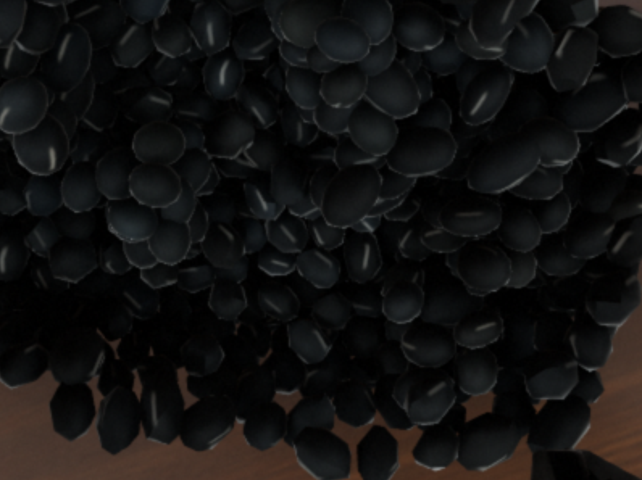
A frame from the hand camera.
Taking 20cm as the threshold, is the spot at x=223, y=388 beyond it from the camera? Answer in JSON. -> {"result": false}
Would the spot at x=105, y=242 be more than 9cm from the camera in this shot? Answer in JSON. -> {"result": true}
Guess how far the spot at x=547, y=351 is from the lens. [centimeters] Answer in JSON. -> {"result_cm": 15.2}
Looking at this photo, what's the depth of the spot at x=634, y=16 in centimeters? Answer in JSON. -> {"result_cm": 13.0}
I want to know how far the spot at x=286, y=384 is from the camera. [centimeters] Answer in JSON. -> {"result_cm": 16.3}
